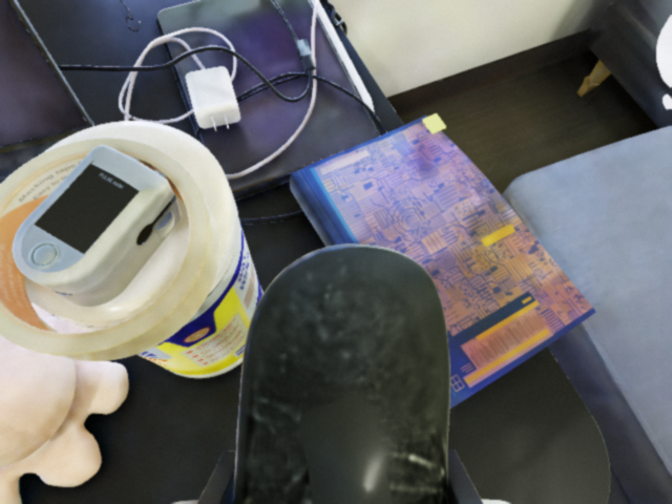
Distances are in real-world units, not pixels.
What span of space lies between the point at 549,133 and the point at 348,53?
1109mm

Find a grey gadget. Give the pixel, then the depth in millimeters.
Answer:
(90, 234), 167 millimeters

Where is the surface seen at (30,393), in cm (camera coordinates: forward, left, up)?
(29.5, 20.0, -9.3)

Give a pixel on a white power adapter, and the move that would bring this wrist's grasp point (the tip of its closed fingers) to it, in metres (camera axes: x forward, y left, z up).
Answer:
(215, 98), offset (0.275, 0.120, 0.233)

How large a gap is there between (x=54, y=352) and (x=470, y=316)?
29.4 centimetres

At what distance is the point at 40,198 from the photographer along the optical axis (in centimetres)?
19.7

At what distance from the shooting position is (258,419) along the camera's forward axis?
0.135 m

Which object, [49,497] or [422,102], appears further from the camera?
[422,102]

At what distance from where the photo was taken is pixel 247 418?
135mm

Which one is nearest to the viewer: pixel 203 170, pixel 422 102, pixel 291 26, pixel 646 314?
pixel 203 170

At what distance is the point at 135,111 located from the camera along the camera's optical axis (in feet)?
1.605

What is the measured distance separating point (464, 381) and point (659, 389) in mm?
544

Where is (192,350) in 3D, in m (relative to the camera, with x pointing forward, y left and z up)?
(0.282, 0.090, -0.062)

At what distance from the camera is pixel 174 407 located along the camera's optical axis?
376 millimetres

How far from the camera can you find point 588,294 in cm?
74.8

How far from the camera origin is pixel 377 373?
0.144 m

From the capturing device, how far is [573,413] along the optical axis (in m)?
0.391

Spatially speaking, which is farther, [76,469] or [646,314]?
[646,314]

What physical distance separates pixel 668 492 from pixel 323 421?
31.35 inches
